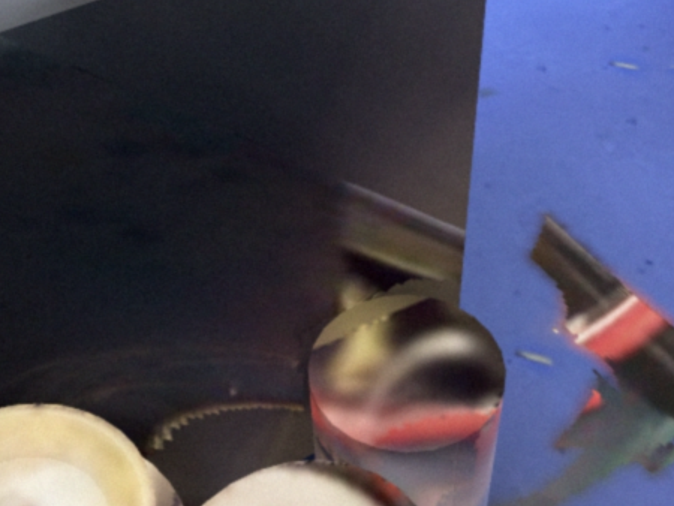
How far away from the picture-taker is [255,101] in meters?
0.150

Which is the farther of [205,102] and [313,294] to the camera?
[313,294]

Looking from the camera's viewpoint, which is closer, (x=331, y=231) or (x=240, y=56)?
(x=240, y=56)

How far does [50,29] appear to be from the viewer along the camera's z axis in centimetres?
12.5

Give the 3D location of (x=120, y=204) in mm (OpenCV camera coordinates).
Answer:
(-32, -7, 148)

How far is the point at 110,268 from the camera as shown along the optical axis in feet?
0.507

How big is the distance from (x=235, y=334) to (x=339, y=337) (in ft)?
0.067

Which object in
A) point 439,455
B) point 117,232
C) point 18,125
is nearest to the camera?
point 18,125

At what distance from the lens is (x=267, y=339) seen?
0.614 feet

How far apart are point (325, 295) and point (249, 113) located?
4.9 centimetres

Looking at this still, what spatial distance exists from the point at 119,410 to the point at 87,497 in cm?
5.0

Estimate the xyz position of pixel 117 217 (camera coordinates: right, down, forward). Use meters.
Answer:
(-0.032, -0.005, 0.149)

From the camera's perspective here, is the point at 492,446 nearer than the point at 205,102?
No

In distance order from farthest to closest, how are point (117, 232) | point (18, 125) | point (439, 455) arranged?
1. point (439, 455)
2. point (117, 232)
3. point (18, 125)

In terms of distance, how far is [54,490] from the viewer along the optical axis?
0.419 feet

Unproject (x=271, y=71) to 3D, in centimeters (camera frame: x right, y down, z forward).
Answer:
(-0.9, -2.7, 14.8)

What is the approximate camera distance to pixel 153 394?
0.587 feet

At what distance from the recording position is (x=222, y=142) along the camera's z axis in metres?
0.151

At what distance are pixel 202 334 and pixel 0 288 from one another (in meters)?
0.041

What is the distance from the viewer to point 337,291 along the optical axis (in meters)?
0.190

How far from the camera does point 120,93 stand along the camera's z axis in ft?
0.446

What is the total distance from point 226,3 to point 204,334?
0.063m
